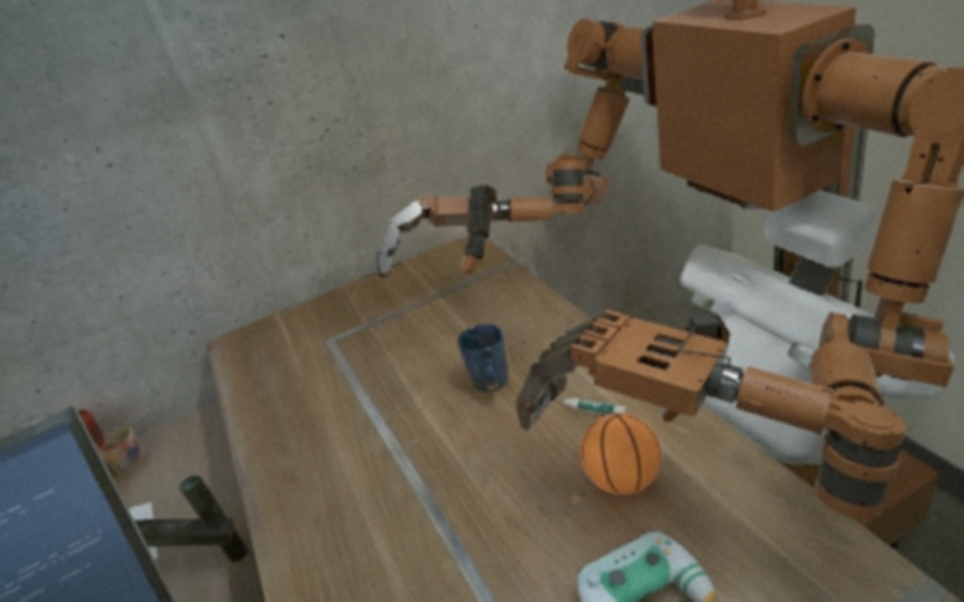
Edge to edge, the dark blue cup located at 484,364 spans 7.8 cm.
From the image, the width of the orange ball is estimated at 11.3 cm.
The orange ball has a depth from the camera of 92.1 cm.
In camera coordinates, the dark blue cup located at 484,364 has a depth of 116.3 cm.
